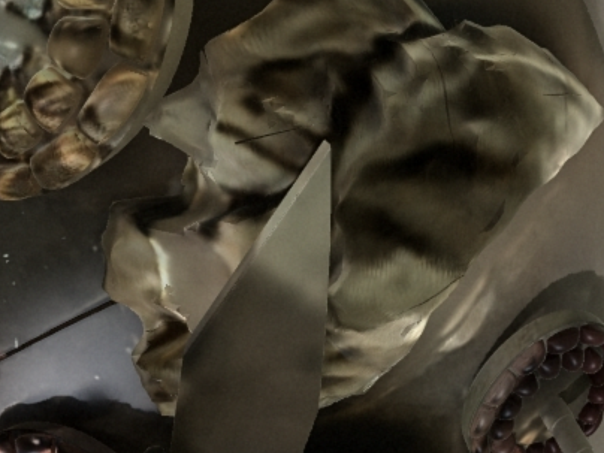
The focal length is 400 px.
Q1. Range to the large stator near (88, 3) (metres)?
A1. Approx. 0.087 m

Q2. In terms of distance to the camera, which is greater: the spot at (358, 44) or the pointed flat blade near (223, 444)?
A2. The spot at (358, 44)

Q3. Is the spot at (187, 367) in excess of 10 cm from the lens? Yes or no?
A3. No

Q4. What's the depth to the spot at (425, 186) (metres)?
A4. Approx. 0.116 m

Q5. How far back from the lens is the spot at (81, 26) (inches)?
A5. Approx. 3.5 in

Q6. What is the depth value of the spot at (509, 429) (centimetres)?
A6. Approx. 19.1 cm

